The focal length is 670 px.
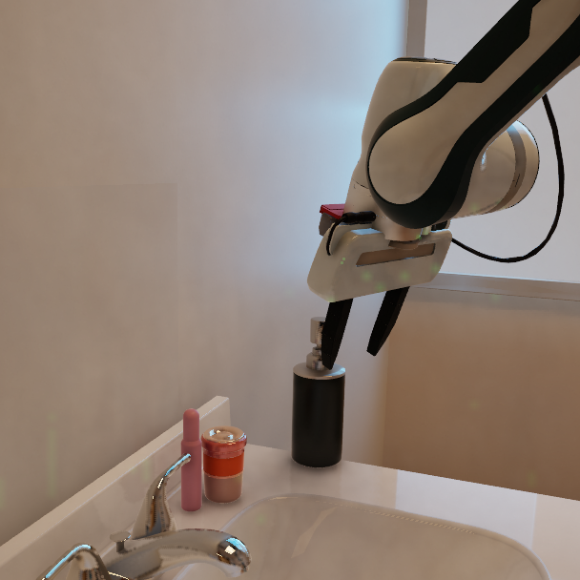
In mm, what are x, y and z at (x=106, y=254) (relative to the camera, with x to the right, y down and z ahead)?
(-178, -35, 646)

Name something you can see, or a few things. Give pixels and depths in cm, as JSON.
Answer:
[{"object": "pink tube", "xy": [189, 505], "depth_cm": 70.2}, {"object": "orange pink container", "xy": [228, 471], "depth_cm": 71.4}, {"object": "black soap dispenser", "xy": [308, 405], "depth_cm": 80.2}, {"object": "faucet handle", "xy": [83, 555], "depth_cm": 51.2}]

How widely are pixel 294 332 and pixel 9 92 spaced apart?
2.488ft

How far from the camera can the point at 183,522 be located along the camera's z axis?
2.247 feet

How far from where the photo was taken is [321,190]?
1.276m

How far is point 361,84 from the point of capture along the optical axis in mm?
1486

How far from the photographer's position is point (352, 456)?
172.6cm

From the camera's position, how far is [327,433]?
0.808 meters

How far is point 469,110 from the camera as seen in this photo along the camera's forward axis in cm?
50.9

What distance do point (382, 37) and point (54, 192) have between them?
1.263m

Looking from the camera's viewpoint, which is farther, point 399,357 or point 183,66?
point 399,357

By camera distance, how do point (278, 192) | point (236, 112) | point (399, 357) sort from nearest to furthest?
point (236, 112) → point (278, 192) → point (399, 357)

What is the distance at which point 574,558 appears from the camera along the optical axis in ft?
2.098

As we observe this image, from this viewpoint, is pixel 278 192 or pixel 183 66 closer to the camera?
pixel 183 66

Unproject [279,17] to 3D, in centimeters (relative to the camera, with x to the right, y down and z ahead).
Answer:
(-1.5, -41.0, 100.9)

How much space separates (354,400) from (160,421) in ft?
3.209

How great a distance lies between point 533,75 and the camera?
1.576 ft

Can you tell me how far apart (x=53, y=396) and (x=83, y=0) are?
0.348 m
